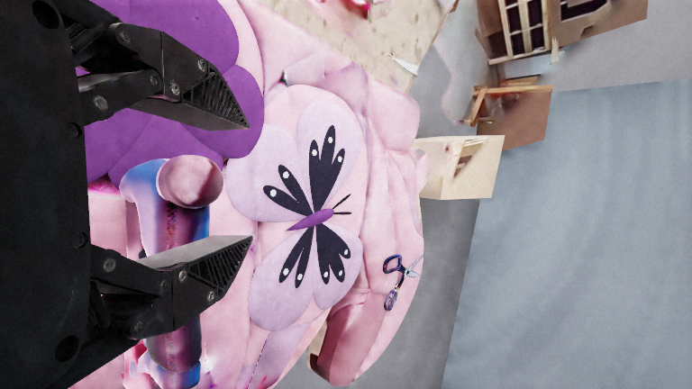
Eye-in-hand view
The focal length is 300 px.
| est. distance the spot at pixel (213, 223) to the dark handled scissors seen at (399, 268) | 18.5 inches. |
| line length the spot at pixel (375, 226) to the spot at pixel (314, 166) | 8.6 inches. |
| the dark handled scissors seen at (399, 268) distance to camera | 27.8 inches. |
